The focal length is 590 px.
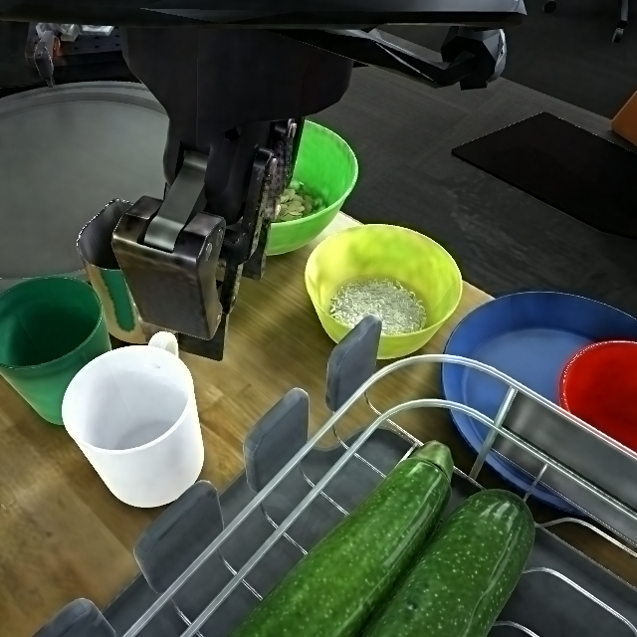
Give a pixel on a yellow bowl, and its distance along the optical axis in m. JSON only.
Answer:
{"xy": [418, 252], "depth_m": 0.484}

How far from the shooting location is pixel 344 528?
0.919 feet

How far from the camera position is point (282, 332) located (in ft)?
1.539

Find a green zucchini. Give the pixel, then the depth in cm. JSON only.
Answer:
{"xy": [476, 590], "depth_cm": 25.7}

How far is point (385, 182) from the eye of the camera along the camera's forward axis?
1846 mm

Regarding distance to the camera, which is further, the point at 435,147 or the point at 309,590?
the point at 435,147

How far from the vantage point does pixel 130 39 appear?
169 mm

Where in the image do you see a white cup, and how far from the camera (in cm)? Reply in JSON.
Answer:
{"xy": [151, 414], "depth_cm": 40.2}

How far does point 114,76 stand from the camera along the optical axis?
0.720m

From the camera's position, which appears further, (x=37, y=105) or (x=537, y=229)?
(x=537, y=229)

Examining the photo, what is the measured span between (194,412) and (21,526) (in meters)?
0.137

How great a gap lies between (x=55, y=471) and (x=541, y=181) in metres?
1.786

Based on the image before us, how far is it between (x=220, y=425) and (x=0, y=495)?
0.145 meters

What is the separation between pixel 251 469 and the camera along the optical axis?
0.898 ft

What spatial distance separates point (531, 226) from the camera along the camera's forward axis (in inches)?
67.92

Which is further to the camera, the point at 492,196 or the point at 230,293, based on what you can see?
the point at 492,196

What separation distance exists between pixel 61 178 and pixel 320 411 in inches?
14.64

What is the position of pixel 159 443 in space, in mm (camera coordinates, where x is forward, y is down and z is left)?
(314, 67, 85)

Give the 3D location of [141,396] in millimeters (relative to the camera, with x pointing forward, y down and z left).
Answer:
(386, 51, 116)

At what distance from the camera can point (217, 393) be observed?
0.431 m
